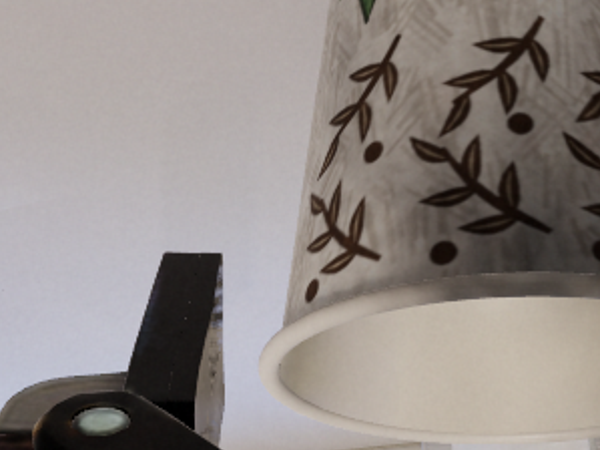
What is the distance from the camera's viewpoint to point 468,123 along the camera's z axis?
8.08 inches

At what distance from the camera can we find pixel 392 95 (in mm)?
215

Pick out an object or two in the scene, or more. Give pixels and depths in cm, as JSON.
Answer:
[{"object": "white patterned paper cup", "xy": [520, 63], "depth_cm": 20.9}]

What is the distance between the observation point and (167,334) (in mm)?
131

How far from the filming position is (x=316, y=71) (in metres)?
0.352

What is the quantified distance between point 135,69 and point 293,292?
0.150m

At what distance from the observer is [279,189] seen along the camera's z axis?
1.378 feet

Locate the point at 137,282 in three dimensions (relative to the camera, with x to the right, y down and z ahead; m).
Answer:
(-0.063, 0.022, 0.497)

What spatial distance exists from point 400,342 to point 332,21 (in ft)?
0.224

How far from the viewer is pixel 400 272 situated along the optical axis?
7.76 inches

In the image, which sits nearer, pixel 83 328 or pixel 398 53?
pixel 398 53

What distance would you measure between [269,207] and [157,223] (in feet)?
0.137

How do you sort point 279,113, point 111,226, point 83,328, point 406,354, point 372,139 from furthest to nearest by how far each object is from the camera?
point 83,328
point 111,226
point 279,113
point 406,354
point 372,139

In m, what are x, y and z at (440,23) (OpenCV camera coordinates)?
(0.024, -0.034, 0.217)

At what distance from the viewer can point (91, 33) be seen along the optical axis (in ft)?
1.104

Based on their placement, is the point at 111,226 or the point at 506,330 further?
the point at 111,226

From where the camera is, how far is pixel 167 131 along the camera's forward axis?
0.385 metres

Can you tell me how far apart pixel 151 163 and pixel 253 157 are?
0.033m
